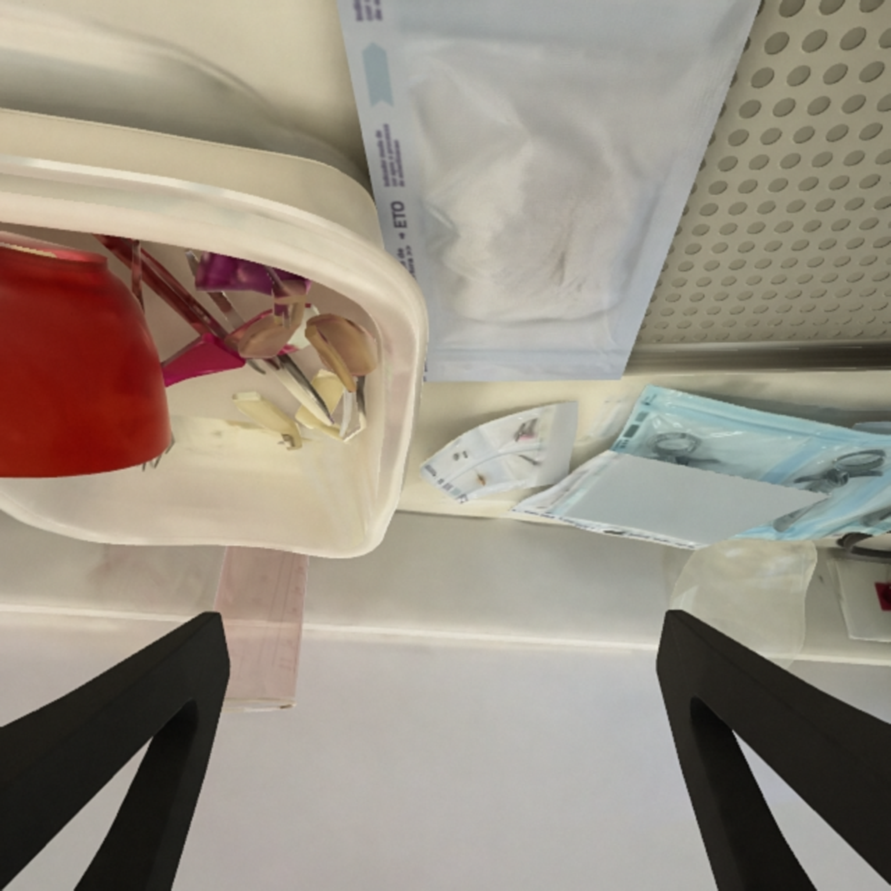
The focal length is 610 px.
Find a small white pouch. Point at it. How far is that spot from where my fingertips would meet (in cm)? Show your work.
Where the fingertips would meet: pixel (444, 637), depth ≈ 11.1 cm
Small white pouch: pixel (499, 443), depth ≈ 39.4 cm
Ahead = object depth - fingertip depth = 39.4 - 11.1 = 28.3 cm
Right of the fingertips ≈ 3.5 cm
Down from the fingertips ≈ -3.6 cm
Straight-line distance = √(ahead² + right² + down²) = √(28.3² + 3.5² + (-3.6)²) = 28.7 cm
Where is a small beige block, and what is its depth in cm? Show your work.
Pixel: (323, 386)
Edges: (318, 371), (338, 401)
Size in the image = √((338 - 318)² + (401 - 371)²) = 36 px
True size ≈ 1.9 cm
Distance = focal length × true size / size in the image = 610 × 1.9 / 36 = 32.2 cm
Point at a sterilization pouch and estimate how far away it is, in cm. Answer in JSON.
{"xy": [694, 514], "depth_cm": 46.0}
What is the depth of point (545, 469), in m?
0.438
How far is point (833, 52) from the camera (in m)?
0.171
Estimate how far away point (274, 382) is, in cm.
32.4
